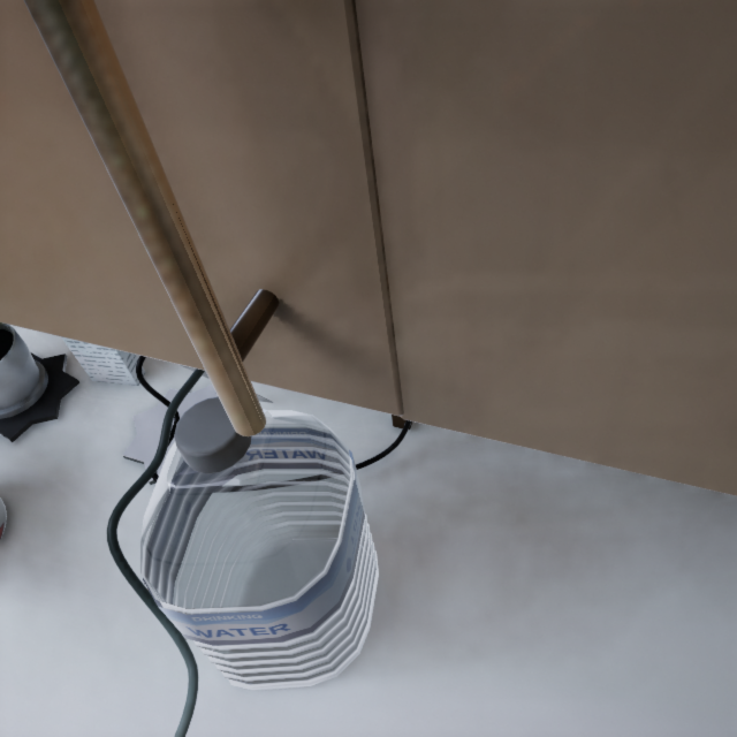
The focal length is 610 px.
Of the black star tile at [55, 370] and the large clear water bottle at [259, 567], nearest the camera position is the large clear water bottle.
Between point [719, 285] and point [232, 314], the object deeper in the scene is point [232, 314].
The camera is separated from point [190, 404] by 31 inches.
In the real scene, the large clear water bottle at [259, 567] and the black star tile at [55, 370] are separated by 23 inches, point to point.
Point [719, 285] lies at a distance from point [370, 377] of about 4 inches.
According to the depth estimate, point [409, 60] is 5 inches from the camera.
